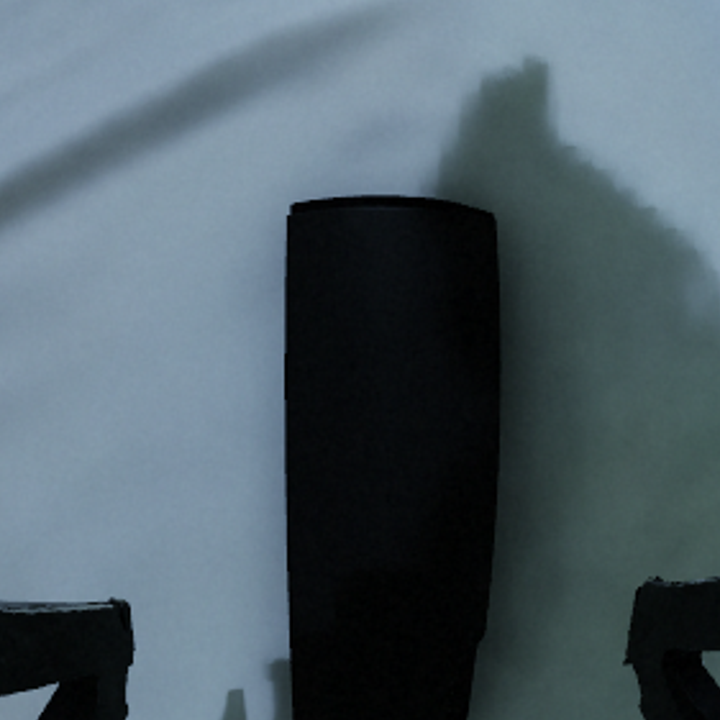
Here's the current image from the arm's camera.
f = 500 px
From this vantage point, how far off is the surface at (490, 319)? Reply in plain English.
The picture puts the surface at (490, 319) at a depth of 11.3 centimetres.
How far away does the surface at (539, 552) sit from the point where this was shot? Reply in plain English.
From the lens, the surface at (539, 552) is about 13.1 centimetres away.
The black glasses case at (431, 431) is how far from the camera? Reply in plain English.
The black glasses case at (431, 431) appears at a camera distance of 10.8 centimetres.
How far would I have to move to get from the surface at (557, 449) to the black glasses case at (431, 431) in a straight line? Reply in plain English.
The surface at (557, 449) and the black glasses case at (431, 431) sit about 4.9 centimetres from each other.
